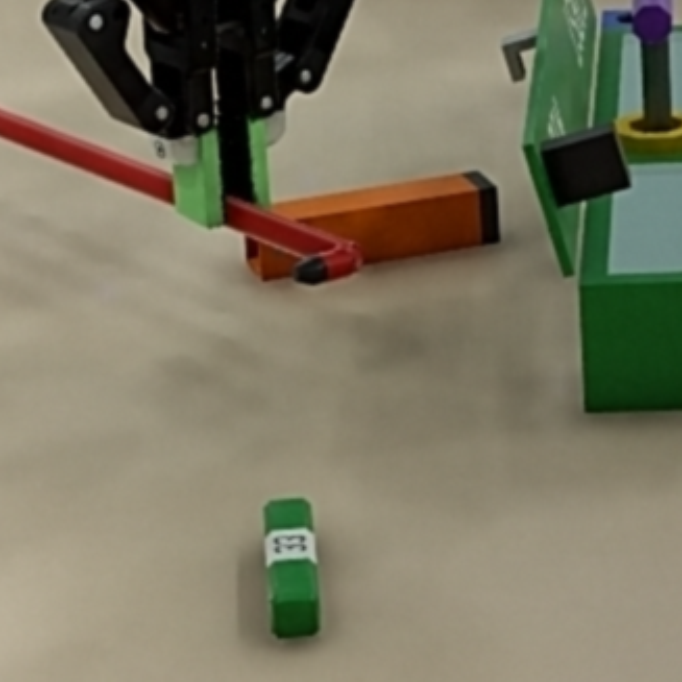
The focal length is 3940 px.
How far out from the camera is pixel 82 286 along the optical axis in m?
1.572

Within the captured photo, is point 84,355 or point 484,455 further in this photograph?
point 84,355

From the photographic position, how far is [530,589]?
1.270 m

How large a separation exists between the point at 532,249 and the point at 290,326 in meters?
0.120

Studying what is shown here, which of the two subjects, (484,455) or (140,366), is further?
(140,366)

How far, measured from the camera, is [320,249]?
1439mm

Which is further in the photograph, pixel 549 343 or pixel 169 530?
pixel 549 343

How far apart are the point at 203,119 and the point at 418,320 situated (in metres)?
0.119

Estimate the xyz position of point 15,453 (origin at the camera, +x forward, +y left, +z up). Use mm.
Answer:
(1409, 117, -40)

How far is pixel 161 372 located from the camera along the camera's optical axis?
1.476 meters

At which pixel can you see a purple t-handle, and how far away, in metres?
[647, 28], 1.487 metres

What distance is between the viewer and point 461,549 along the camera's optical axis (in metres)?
1.303

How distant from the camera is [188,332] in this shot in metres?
1.514

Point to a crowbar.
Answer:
(90, 155)

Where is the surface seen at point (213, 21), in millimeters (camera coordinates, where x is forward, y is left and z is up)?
(1452, 47, 118)

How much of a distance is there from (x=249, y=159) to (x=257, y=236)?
32 mm

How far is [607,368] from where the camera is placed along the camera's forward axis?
1.401 metres

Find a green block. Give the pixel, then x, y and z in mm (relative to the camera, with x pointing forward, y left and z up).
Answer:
(299, 541), at (1277, 14, -65)

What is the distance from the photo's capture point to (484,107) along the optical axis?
1.761 metres

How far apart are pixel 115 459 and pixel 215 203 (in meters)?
0.130
